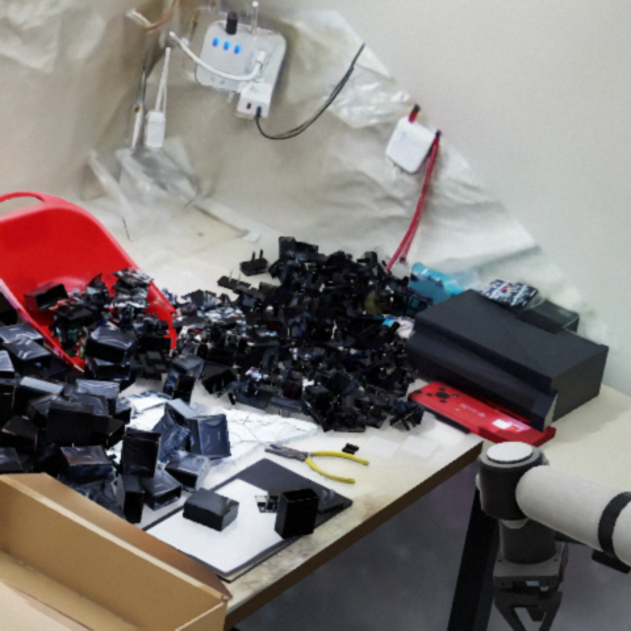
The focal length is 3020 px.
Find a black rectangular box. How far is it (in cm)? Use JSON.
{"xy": [205, 510], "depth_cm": 348.4}
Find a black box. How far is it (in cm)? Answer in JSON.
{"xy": [555, 366], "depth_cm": 384.9}
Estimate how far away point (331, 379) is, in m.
3.801
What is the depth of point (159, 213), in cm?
421.5
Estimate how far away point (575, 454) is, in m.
3.808
